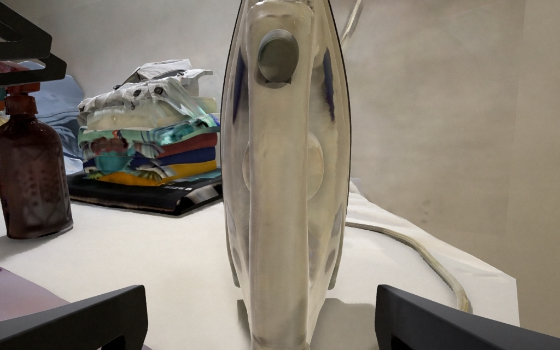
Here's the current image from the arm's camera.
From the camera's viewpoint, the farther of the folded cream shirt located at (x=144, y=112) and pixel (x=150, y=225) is the folded cream shirt located at (x=144, y=112).
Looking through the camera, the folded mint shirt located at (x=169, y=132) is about twenty-one inches away.
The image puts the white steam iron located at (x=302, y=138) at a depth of six inches.
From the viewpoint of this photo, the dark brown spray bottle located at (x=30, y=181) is sixteen inches away.
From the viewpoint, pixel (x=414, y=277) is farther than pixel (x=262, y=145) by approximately six inches.
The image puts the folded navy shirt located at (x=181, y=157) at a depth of twenty-four inches.
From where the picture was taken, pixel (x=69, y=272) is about thirteen inches away.
